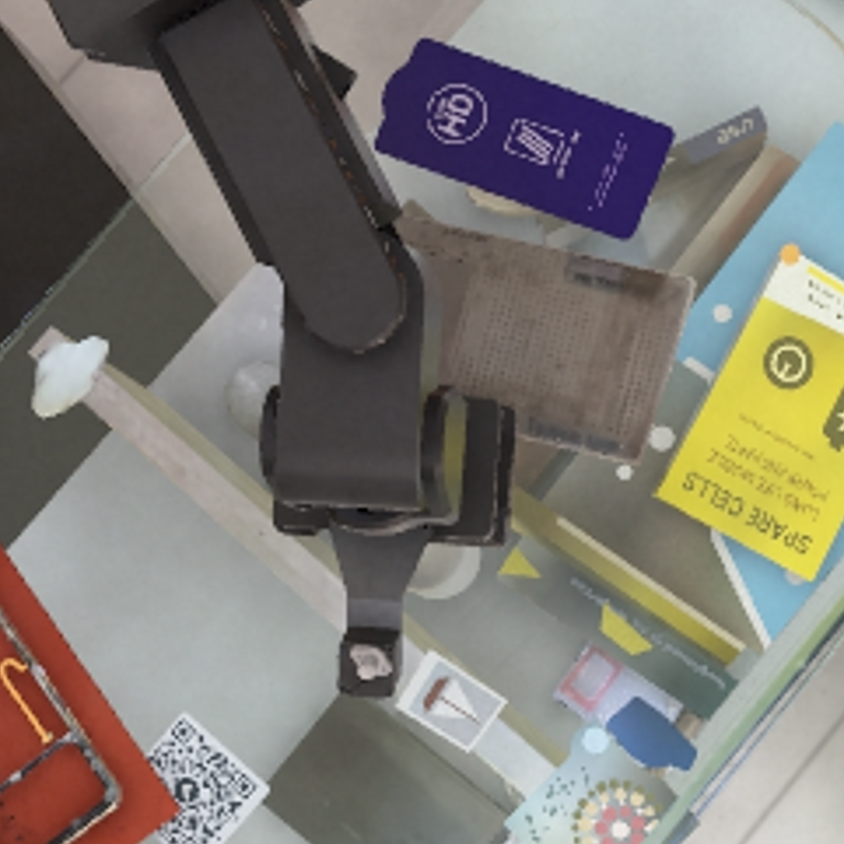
Operator: Quick check: the purple screen guard card wider than 12 centimeters? True or false?
Robot: false
Operator: What is the longest dimension of the purple screen guard card?
Robot: 16.3 centimeters
